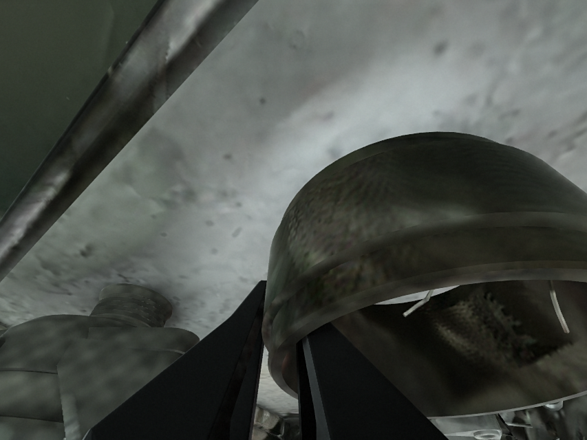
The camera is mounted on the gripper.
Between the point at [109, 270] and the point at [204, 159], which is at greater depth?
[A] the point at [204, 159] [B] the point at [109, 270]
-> B
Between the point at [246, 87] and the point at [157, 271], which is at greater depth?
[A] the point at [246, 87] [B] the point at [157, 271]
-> B
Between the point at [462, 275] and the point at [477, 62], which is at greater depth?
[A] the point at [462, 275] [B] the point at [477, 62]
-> B
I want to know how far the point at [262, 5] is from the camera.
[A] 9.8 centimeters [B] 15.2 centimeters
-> A
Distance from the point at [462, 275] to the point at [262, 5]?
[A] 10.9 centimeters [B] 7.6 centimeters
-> A
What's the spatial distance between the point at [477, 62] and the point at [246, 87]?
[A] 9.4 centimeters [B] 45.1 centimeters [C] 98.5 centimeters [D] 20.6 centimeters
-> A
